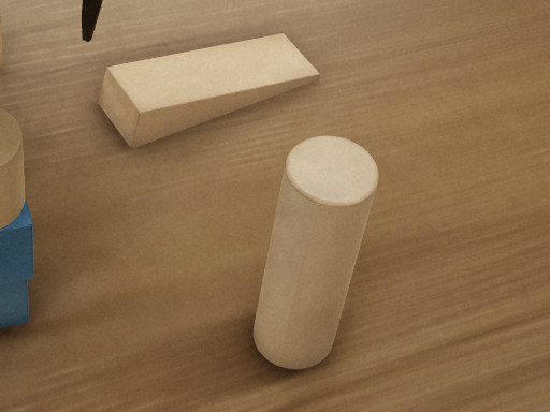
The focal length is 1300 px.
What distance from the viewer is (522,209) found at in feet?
1.72

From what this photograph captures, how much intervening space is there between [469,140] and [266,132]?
0.09 metres

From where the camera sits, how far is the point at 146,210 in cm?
50.1

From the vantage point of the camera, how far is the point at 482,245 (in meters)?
0.51

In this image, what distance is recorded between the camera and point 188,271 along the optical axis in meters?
0.48

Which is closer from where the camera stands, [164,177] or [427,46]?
[164,177]

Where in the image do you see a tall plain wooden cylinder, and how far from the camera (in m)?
(303, 220), 0.402 m

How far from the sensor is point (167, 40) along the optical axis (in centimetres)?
56.4

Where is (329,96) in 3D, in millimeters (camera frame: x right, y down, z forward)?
(23, -47, 554)

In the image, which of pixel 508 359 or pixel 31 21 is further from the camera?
pixel 31 21

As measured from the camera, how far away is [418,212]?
1.696ft

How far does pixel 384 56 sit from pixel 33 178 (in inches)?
6.61

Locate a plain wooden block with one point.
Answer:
[156, 88]

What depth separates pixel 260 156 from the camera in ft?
1.73

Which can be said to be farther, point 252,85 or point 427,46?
point 427,46

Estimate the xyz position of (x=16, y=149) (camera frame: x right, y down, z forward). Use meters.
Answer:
(-0.079, -0.017, 0.395)

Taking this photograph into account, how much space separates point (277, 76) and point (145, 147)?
0.218 ft

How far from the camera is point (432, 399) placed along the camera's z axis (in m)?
0.46

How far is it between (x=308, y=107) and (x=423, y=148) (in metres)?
0.05
